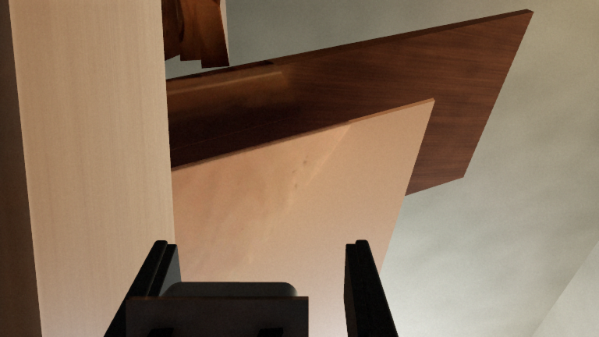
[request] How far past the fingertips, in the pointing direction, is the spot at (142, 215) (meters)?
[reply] 0.209 metres
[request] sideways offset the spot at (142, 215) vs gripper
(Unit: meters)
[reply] 0.107 metres to the left
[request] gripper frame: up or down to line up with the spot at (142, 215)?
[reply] down
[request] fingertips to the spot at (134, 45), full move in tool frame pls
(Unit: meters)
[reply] 0.111 metres to the left, 0.012 metres up and 0.260 metres forward
